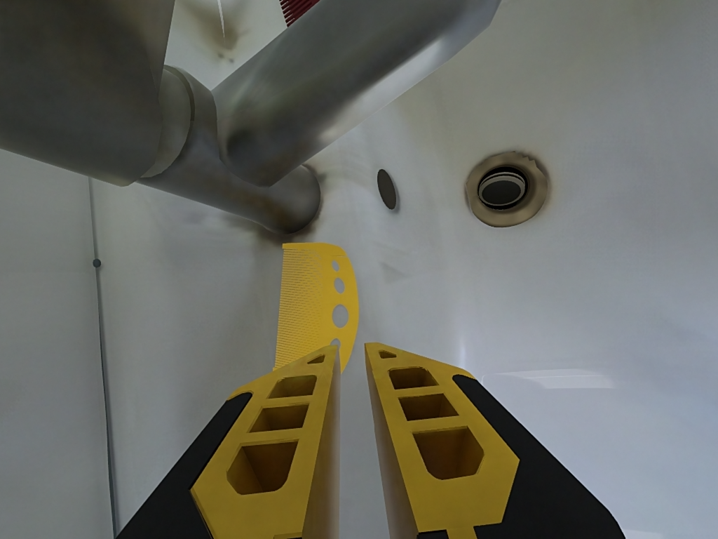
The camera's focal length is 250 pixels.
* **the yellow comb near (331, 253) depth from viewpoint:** 15.3 cm
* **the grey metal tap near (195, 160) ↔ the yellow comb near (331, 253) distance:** 8.3 cm
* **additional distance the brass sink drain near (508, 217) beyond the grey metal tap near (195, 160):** 14.6 cm
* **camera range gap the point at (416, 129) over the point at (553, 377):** 4.4 cm
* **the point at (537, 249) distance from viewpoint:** 22.1 cm
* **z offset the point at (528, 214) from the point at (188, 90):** 14.5 cm
